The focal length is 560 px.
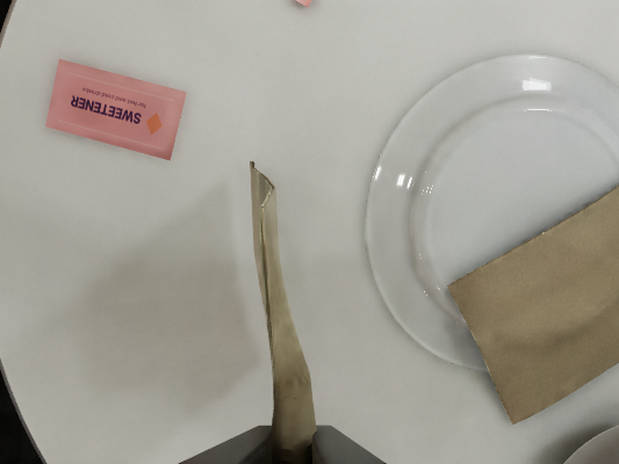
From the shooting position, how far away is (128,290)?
30.6cm

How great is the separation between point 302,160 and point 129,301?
0.12 m

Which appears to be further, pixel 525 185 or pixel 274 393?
pixel 525 185

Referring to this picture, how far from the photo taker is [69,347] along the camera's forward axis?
0.31 metres

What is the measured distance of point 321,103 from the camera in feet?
0.99

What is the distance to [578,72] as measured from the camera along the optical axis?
313 millimetres

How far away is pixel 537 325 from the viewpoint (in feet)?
1.04

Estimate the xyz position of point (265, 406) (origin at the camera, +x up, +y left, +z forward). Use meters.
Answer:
(-0.101, 0.025, 0.325)

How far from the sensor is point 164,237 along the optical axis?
0.997ft

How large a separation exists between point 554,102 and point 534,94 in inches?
0.46

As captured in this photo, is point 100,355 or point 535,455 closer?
point 100,355

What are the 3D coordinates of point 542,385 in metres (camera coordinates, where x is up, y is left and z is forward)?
(-0.093, -0.142, 0.335)

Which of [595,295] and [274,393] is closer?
[274,393]

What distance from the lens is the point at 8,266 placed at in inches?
11.70

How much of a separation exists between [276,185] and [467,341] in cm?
14.5

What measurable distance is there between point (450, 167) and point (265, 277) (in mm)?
203

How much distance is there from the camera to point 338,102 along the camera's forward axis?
30.4cm
